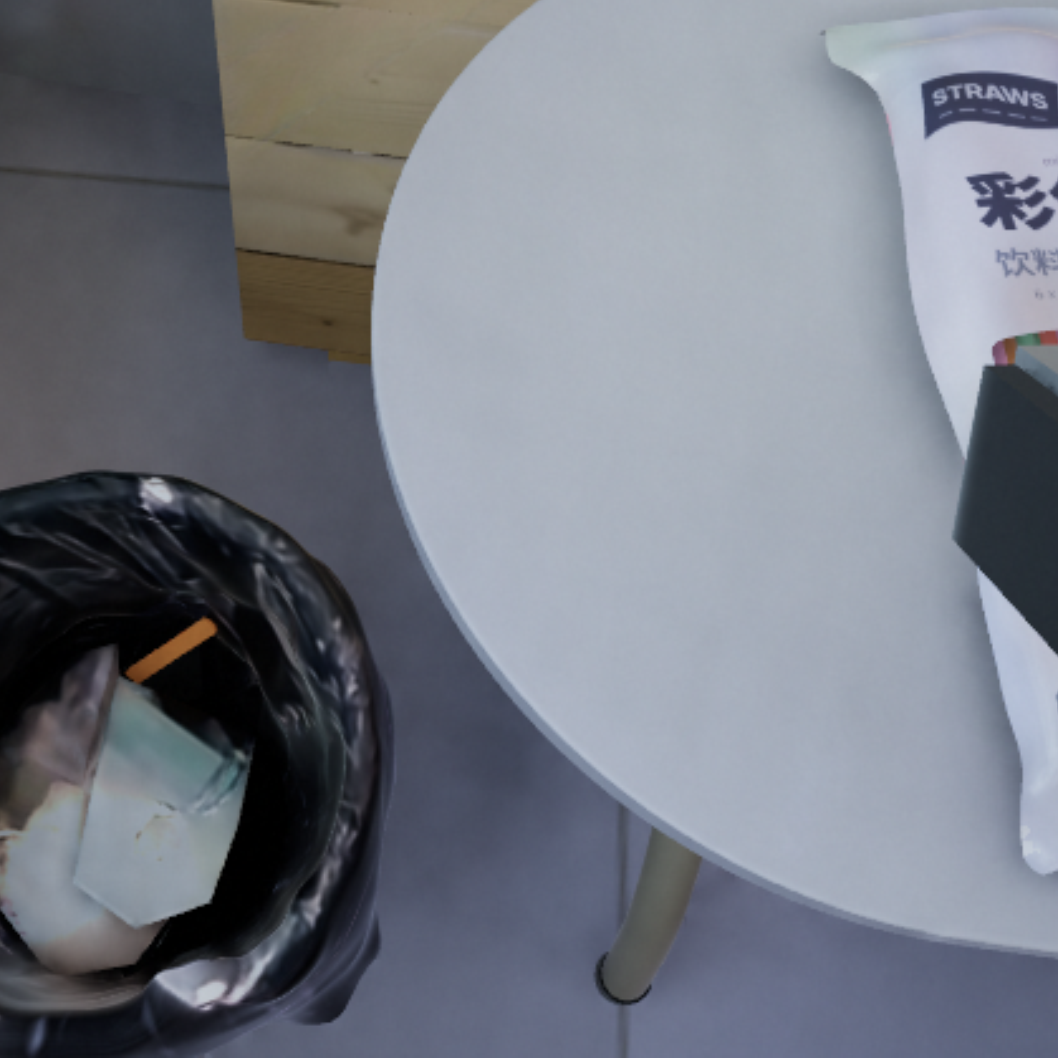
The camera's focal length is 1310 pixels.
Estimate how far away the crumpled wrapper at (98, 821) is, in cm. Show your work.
Real size ≈ 12.8 cm
Endpoints: (22, 937), (179, 702)
Apparent size = √((179 − 22)² + (937 − 702)²) = 283 px
Distance from the camera = focal length × real size ÷ apparent size = 1310 × 12.8 ÷ 283 = 59.3 cm
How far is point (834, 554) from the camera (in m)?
0.413
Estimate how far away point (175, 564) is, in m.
0.610
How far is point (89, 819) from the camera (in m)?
0.620
